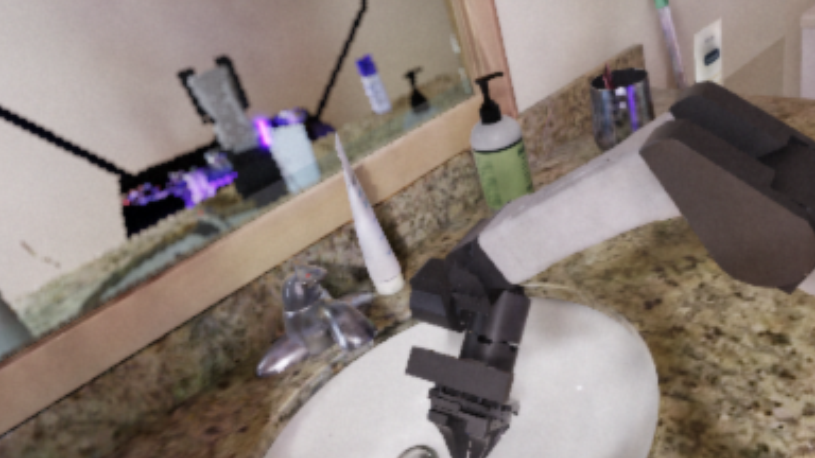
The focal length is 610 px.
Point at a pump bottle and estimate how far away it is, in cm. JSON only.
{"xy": [501, 170], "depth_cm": 78.3}
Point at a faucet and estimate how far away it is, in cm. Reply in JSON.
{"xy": [332, 325], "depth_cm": 59.4}
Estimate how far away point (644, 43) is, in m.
1.068
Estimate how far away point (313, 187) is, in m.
0.722
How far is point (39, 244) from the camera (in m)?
0.562
